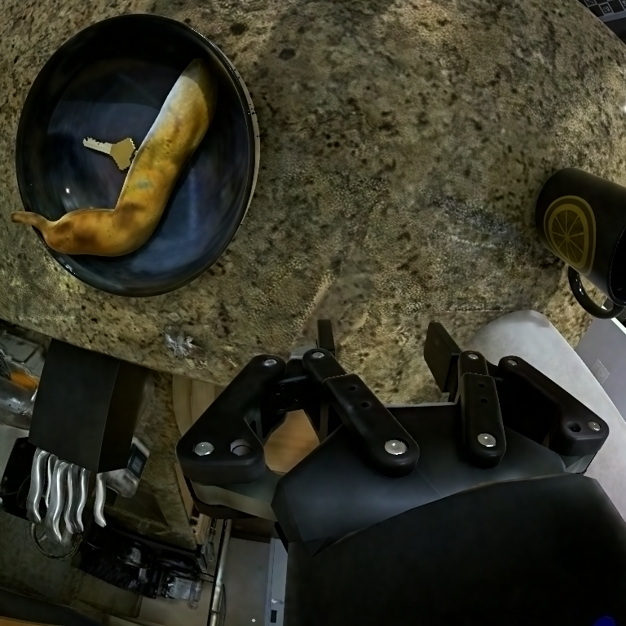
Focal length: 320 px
Prompt: Which object has the greater depth, the black mug at pixel (x=587, y=206) or the knife at pixel (x=51, y=535)?
Response: the knife

Prompt: I want to know how far the keys at pixel (x=126, y=155) is from the camera. I need it in centimetres.
Response: 19.0 centimetres

Prompt: Which of point (x=599, y=266) or point (x=235, y=76) is the shorter distance from the camera?
Response: point (x=235, y=76)

Prompt: Of the two, point (x=363, y=327) and point (x=146, y=494), which one is farther back?
Response: point (x=146, y=494)

Prompt: Along the viewing direction, how far away is point (x=595, y=278), in centimetres?
Response: 16.1 centimetres

Prompt: What distance is point (x=239, y=504) from the camera at, in centimetres?
Response: 7.2 centimetres

Prompt: Depth of point (x=131, y=207) from the viewer, in centimetres?
Response: 18.0 centimetres

